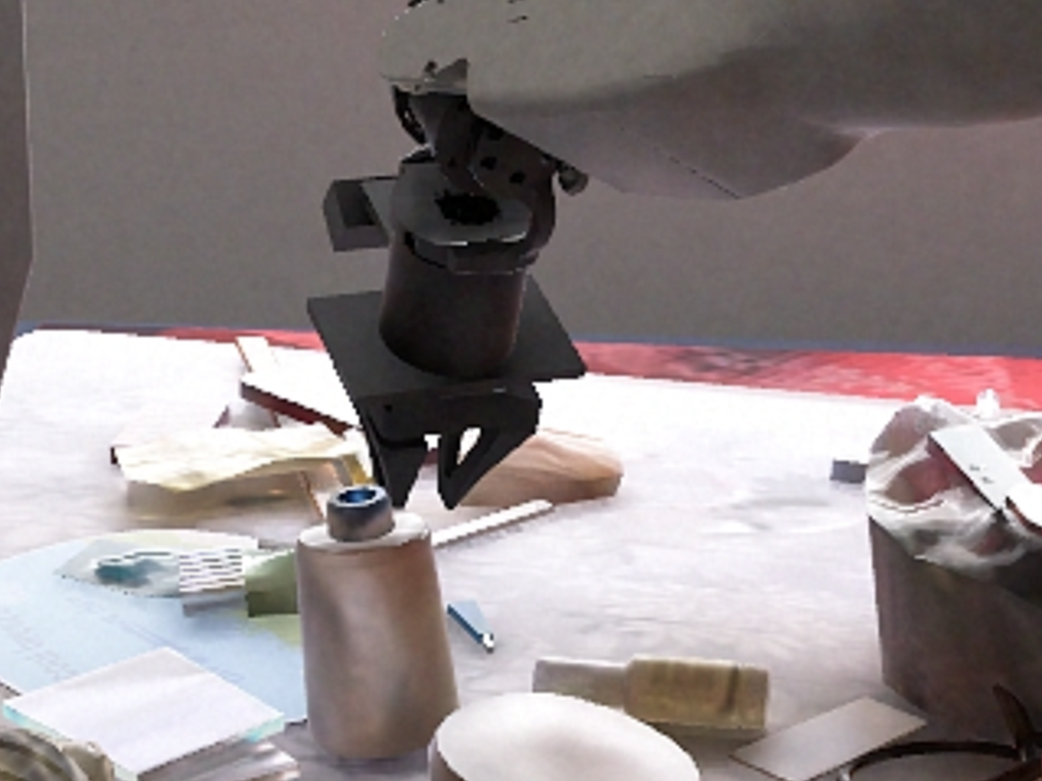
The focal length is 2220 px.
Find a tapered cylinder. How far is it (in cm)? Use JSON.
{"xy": [387, 589], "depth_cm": 85.1}
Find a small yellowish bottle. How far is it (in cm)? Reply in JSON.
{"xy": [707, 694], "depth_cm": 90.5}
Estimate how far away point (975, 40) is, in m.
0.654
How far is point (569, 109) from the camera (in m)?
0.750
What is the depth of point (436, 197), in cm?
88.9
